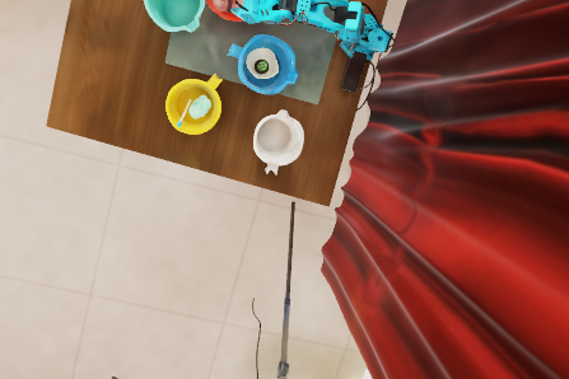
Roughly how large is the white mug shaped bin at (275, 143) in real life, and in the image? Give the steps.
Actual span ≈ 12.4 cm
Edges: (256, 153), (302, 127)
Span in pixels = √((302 − 256)² + (153 − 127)²) = 53 px
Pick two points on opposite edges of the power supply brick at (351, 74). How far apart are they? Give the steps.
Actual span ≈ 9.5 cm
Edges: (347, 90), (359, 52)
Span in pixels = √((359 − 347)² + (90 − 52)²) = 40 px
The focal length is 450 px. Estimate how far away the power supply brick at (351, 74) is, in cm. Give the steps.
Depth = focal length × actual span ÷ span in pixels = 450 × 9.5 ÷ 40 = 106.9 cm
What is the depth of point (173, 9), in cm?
108.1
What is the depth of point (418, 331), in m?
1.125
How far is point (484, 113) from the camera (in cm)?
109.5
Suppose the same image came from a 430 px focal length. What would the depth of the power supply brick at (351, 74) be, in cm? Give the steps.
Depth = focal length × actual span ÷ span in pixels = 430 × 9.5 ÷ 40 = 102.1 cm
